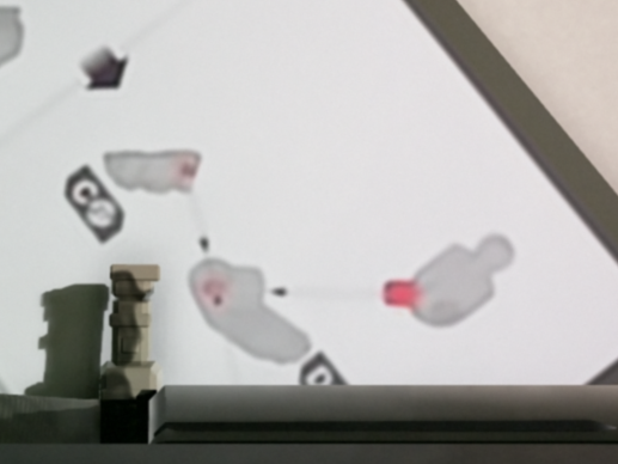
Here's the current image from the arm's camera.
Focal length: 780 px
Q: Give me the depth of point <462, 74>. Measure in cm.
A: 11.9 centimetres.
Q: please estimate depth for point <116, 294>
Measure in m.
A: 0.098 metres.
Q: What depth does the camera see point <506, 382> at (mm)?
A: Around 120 millimetres.
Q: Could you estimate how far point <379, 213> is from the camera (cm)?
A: That's 11.7 centimetres.
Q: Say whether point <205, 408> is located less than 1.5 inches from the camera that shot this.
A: yes
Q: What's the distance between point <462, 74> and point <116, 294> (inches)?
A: Close to 2.4 inches.
